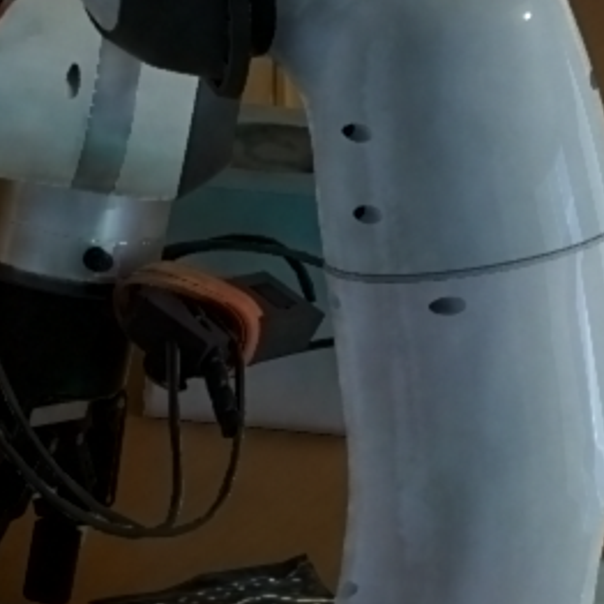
Prompt: Point <446, 151> is how far from the camera, in feet?
Response: 6.5 ft

Prompt: Depth ordering question: point <595, 533> in front of point <236, 453> relative to the camera? Write 1 for yes and 0 for no.
Response: 1

Prompt: Kindly provide the distance between point <404, 393> and point <245, 535>. Give it in feet.
Response: 2.5 ft

Prompt: Pick the nearer of point <91, 164> and point <482, 254>.
Response: point <482, 254>

Prompt: How much distance separates the camera from point <404, 393>, in feet?
Response: 6.5 ft

Prompt: How far does the camera sit from point <245, 535>, in feet?
Response: 9.0 ft

